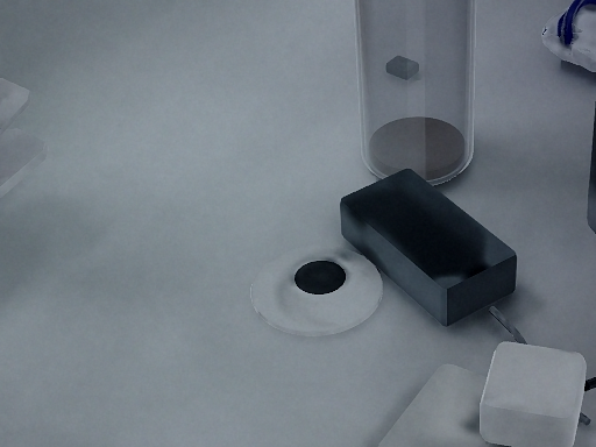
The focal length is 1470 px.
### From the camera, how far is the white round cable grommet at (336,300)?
81.4 cm

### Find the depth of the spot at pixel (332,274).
83.2 cm

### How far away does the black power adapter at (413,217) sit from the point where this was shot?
82.5 cm

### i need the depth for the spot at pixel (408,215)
82.6 cm

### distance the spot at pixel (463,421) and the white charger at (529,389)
4.2 cm

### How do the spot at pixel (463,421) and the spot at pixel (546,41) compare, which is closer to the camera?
The spot at pixel (463,421)

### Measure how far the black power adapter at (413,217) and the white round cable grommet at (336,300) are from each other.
6.5 cm

